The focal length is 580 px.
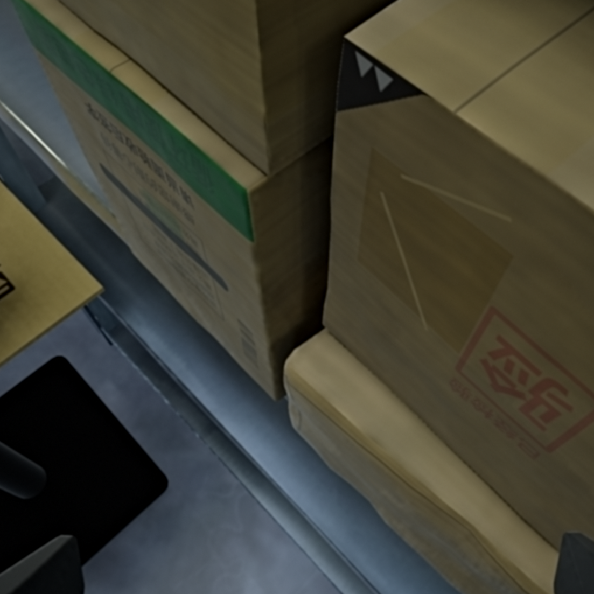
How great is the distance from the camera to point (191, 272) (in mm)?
280

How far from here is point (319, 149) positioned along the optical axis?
0.180 meters

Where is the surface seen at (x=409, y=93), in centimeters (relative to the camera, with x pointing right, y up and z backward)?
(2.3, 4.1, -11.8)

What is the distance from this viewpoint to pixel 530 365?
14.0 centimetres

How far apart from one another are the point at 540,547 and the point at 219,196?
6.38 inches

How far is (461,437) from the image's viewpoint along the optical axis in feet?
0.651

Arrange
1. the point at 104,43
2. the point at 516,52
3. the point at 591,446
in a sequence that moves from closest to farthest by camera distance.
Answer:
the point at 516,52, the point at 591,446, the point at 104,43

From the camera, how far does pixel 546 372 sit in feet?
0.447

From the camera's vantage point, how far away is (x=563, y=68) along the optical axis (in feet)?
0.379

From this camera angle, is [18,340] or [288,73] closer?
[288,73]

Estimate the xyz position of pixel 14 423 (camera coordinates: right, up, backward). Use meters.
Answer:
(-0.579, -0.259, -1.199)

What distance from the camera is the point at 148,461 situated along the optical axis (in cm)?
115.4

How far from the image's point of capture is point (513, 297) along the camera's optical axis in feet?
0.428

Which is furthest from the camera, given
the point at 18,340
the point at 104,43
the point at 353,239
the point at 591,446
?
the point at 18,340

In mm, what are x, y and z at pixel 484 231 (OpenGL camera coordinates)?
(41, 14, -125)

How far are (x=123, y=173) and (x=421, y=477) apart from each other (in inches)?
7.03

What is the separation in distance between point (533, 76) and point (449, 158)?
0.022 metres

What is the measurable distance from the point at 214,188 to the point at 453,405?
0.104 meters

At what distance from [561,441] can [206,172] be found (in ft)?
0.419

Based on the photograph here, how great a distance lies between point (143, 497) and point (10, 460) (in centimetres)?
25.1

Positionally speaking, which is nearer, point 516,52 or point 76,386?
point 516,52

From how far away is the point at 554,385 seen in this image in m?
0.137

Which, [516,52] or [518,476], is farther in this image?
[518,476]
